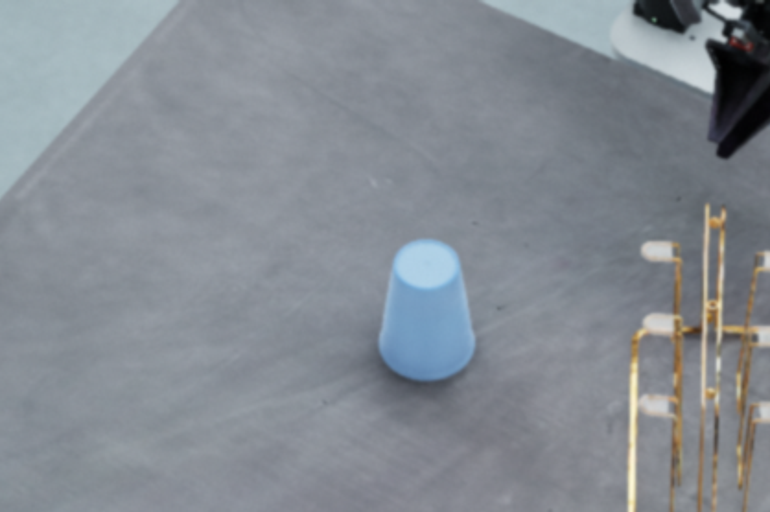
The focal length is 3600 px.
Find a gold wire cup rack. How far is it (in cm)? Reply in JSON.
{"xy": [667, 325], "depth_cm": 297.2}
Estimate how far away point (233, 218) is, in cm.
323.4
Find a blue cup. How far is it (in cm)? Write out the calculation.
Location: (431, 286)
Edge pixels: (427, 239), (427, 381)
Size in the image = 381 - 239 = 142 px
Actual size ≈ 12.7 cm
Distance = focal length * actual size / size in the image = 3600 * 12.7 / 142 = 322.0 cm
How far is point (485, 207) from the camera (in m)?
3.242
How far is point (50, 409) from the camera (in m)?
3.097
